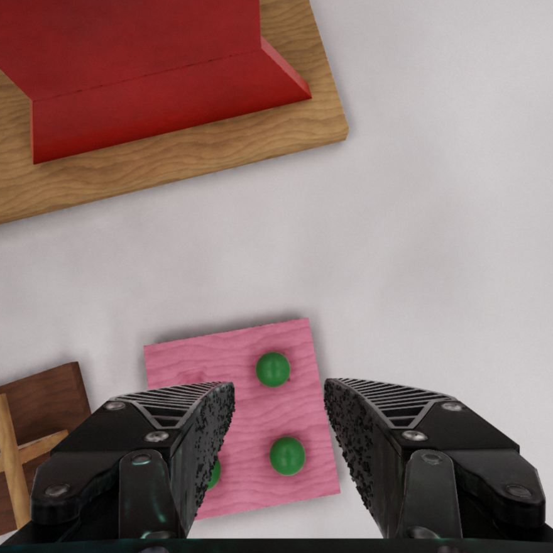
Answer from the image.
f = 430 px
Operator: Work out how far point (x=551, y=46) is from the camera's viewpoint.
[A] 26.5 centimeters
[B] 40.8 centimeters
Robot: [A]
Operator: For my depth test, please say which of point (x=77, y=533) and the green ball seen at (x=278, y=370) is the farther object.
[A] point (x=77, y=533)
[B] the green ball seen at (x=278, y=370)
Robot: [B]
Operator: Is point (x=70, y=26) located more distant from the camera compared to point (x=496, y=40)?
[A] Yes
[B] No
Robot: [B]
Operator: Tell me which of point (x=399, y=479) and point (x=332, y=496) is more distant from the lens.
[A] point (x=399, y=479)
[B] point (x=332, y=496)
Robot: [B]
Operator: Distance of point (x=496, y=40) relative to the green ball seen at (x=278, y=370)?
[A] 39.6 centimeters
[B] 24.4 centimeters
[C] 104.7 centimeters
[D] 64.4 centimeters
Robot: [B]
Operator: camera to point (x=465, y=535) distance pls
[A] 6.9 centimeters
[B] 9.7 centimeters
Robot: [A]
Operator: How far from point (x=399, y=479) is point (x=551, y=46)?
[A] 29.5 centimeters
[B] 60.3 centimeters
[C] 14.5 centimeters
Robot: [A]
